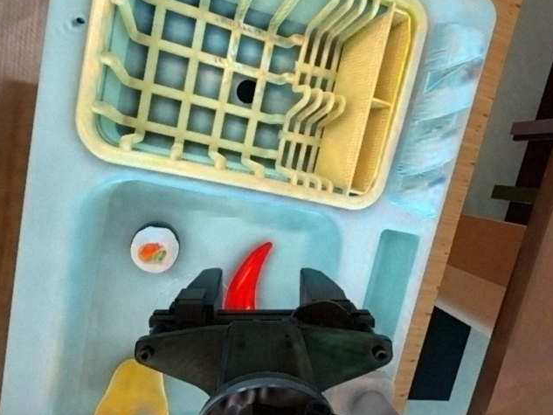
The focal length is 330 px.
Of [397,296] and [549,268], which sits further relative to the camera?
[549,268]

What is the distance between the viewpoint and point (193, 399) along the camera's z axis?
272mm

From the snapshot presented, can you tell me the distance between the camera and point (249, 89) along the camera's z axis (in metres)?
0.270

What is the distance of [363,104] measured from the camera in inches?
8.26

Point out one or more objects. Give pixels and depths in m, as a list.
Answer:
- yellow dish rack (377, 67): 0.205 m
- red pepper (242, 289): 0.249 m

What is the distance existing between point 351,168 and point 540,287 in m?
0.212

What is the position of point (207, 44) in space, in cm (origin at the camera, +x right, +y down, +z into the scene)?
(-4.8, -11.4, 23.0)

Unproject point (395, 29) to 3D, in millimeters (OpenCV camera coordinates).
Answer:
(74, -112, 215)

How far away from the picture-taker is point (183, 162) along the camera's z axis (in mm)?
179

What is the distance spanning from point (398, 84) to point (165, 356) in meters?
0.198

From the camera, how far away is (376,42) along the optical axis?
20.9 centimetres

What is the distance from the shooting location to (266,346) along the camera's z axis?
11.0cm

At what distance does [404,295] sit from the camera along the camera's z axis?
24.8 centimetres

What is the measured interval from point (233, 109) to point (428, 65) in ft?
0.425

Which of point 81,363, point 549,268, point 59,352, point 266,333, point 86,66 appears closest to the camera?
point 266,333

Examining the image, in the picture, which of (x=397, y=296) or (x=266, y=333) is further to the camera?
(x=397, y=296)

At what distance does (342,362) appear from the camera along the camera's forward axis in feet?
0.424

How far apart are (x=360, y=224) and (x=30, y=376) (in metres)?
0.220
